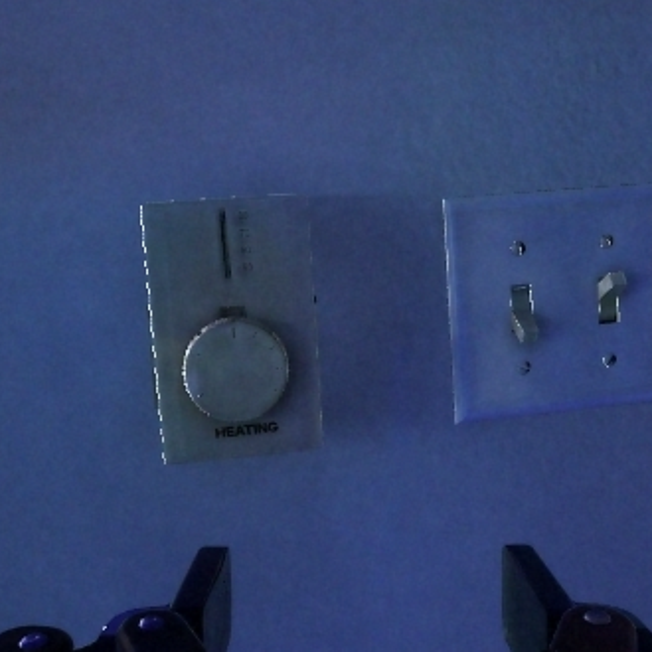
The approach depth from the fingertips to point 249,184 is about 0.168 metres.
For alignment with the thermostat dial at 244,380, the direction of travel is left.
Centering the claw on the light switch at 534,382 means moving it 0.092 metres to the right and 0.019 metres up.
Right now, point 6,238 is 0.240 metres from the gripper tips.
The side offset from the fingertips to the light switch toggle at 524,313 works out to 0.086 metres to the right.
The along-axis distance from the fingertips to the thermostat dial at 244,380 works out to 0.126 metres.
